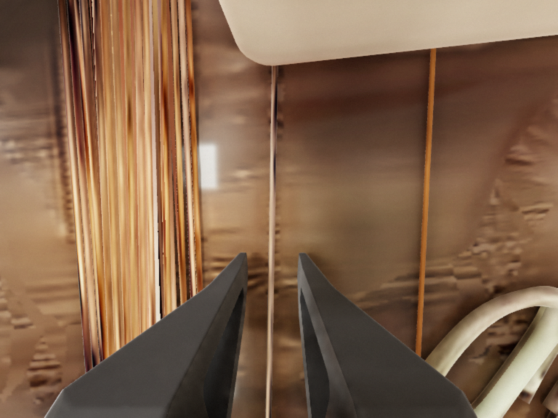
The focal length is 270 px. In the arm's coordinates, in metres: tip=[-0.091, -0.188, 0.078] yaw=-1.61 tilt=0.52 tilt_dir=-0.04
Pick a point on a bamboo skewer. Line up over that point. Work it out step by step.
Bamboo skewer: pixel (105, 78)
Going straight down, the gripper lands at: (273, 261)
Error right in the picture ≈ -0.071 m
Error up in the picture ≈ 0.079 m
Picture right, in the arm's axes = (cos(yaw), sin(yaw)) = (cos(-1.61), sin(-1.61)) = (-0.039, -0.999)
Picture up, in the arm's axes = (-sin(yaw), cos(yaw)) = (0.999, -0.039)
Move = error right × picture right + error up × picture up = -0.071 × (-0.039, -0.999) + 0.079 × (0.999, -0.039) = (0.082, 0.068) m
Goal = tip + move = (-0.091, -0.188) + (0.082, 0.068) = (-0.009, -0.120) m
Length of the move = √(0.082² + 0.068²) = 0.107 m
Lined up already (within 0.02 m)? 0.107 ≥ 0.02, so no
